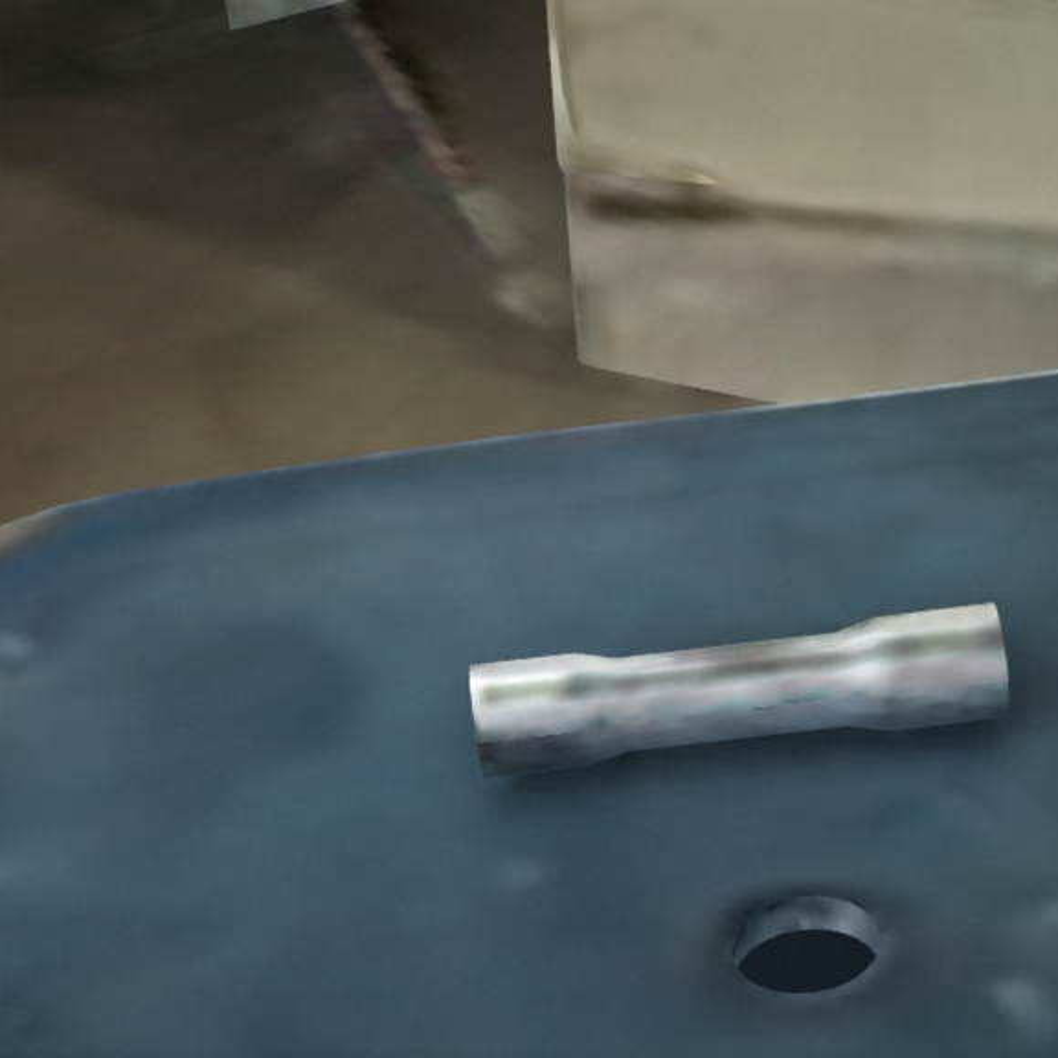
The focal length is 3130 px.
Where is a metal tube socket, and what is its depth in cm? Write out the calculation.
Pixel: (566, 695)
Edge pixels: (474, 722), (1006, 659)
Size in pixels = √((1006 − 474)² + (722 − 659)²) = 536 px
Real size ≈ 7.1 cm
Depth = focal length × real size ÷ size in pixels = 3130 × 7.1 ÷ 536 = 41.5 cm
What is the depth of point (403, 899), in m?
0.413
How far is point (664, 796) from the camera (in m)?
0.423
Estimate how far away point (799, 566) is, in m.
0.464
